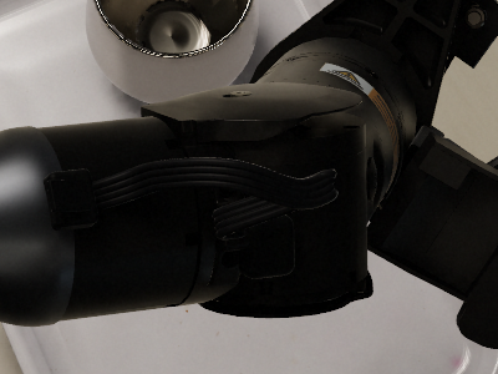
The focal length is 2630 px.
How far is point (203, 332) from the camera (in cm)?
112.2
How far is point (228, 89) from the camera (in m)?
0.80
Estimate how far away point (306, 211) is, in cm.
76.9
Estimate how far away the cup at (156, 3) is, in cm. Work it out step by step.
Actual span: about 7.2 cm
Edge pixels: (86, 3), (258, 3)
Span in the image = 258 - 86 = 172 px
Distance = focal length * actual span / span in the image = 2630 * 7.2 / 172 = 110.1 cm
